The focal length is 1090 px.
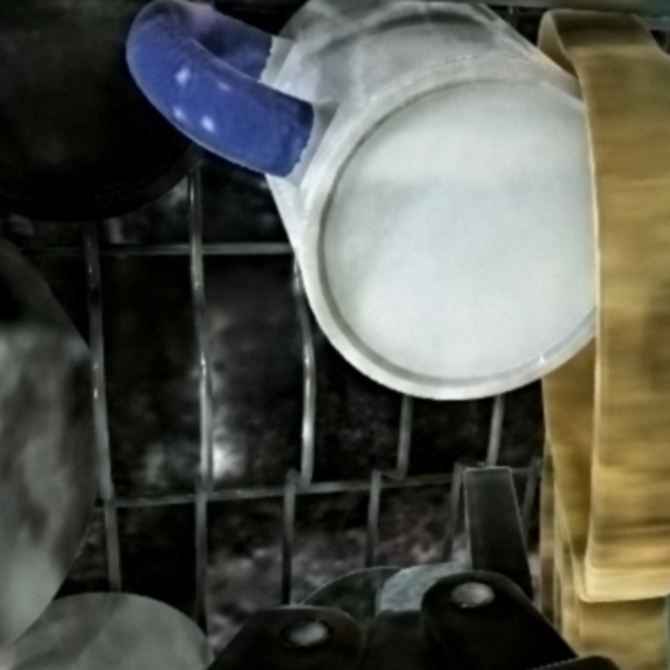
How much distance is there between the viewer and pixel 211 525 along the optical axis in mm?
451

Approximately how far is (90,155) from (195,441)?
150 mm

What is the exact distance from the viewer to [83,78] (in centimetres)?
30.2

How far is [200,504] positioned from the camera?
377mm

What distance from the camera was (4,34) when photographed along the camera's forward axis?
0.294 meters

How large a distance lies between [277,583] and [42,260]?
17.4cm

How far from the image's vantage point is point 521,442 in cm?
45.9

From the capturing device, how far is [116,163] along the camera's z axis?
0.313 meters

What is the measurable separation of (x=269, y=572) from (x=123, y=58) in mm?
243

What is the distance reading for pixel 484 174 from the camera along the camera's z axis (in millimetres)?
236

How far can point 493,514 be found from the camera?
0.144 m

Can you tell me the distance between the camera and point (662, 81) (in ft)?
0.691

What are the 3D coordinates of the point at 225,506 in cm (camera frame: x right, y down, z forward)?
(-4.4, 7.0, 44.7)

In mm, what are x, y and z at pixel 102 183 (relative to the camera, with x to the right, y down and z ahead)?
(-64, -42, 315)

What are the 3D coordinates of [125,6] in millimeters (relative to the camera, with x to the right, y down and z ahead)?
(-53, -85, 296)

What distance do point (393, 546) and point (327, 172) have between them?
0.278m
